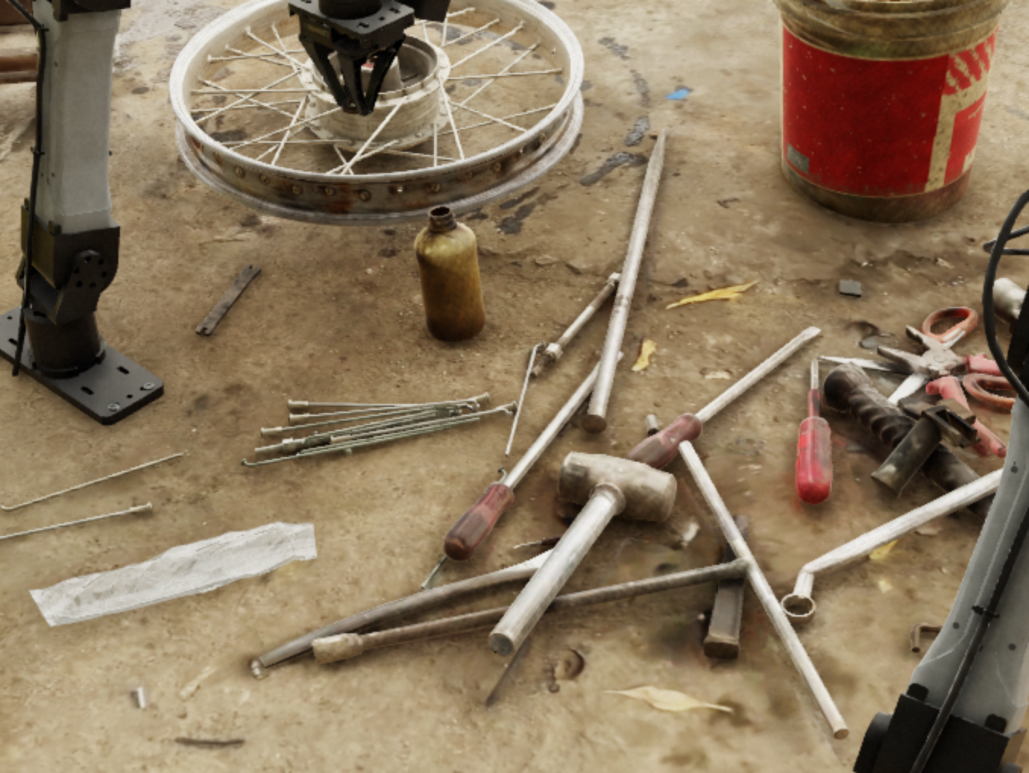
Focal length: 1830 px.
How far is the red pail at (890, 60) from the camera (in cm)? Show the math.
Real span ≈ 19.4 cm
Edges: (780, 34), (987, 84)
Span in the image = √((987 − 780)² + (84 − 34)²) = 213 px
Depth = focal length × real span / span in the image = 1830 × 19.4 / 213 = 166.7 cm
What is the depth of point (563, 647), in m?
1.356
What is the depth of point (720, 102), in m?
1.921
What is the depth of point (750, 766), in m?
1.256
